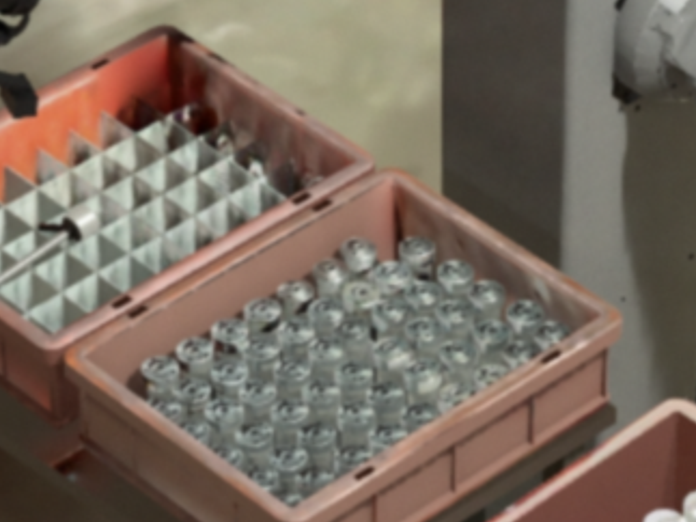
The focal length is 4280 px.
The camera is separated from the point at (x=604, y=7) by 13.6 ft.
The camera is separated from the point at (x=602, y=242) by 14.2 ft.
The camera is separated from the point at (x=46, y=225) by 14.0 ft.
